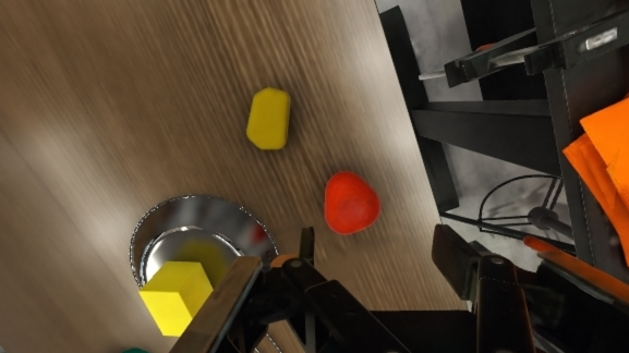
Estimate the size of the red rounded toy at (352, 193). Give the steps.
Physical size ≈ 4.4 cm
Endpoints: (352, 172), (352, 232)
Size in pixels = 232 - 172 = 60 px
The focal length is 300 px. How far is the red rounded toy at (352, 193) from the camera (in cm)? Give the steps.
Depth = focal length · physical size / size in pixels = 300 · 4.4 / 60 = 22.0 cm
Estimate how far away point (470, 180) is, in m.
0.95
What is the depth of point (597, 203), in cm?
23.3
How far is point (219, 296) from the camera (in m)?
0.09
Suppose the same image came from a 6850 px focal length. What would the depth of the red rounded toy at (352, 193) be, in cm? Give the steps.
Depth = focal length · physical size / size in pixels = 6850 · 4.4 / 60 = 502.3 cm
